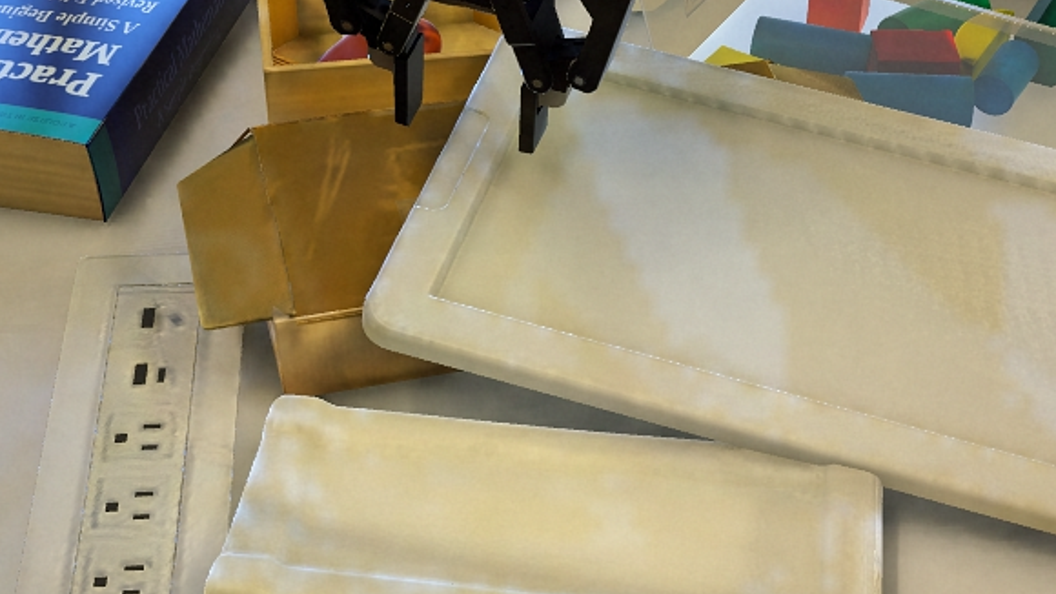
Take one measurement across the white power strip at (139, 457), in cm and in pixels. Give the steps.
Physical span ~ 7.9 cm
Opposite edges: (42, 449), (232, 466)
Span in pixels = sqrt((232 - 42)**2 + (466 - 449)**2) = 191 px
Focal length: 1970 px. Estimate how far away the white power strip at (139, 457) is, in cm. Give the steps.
Depth = focal length * physical span / span in pixels = 1970 * 7.9 / 191 = 81.5 cm
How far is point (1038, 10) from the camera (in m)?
1.03
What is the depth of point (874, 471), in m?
0.76
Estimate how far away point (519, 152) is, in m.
0.87
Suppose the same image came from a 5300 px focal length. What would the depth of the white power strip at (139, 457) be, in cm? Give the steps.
Depth = focal length * physical span / span in pixels = 5300 * 7.9 / 191 = 219.2 cm
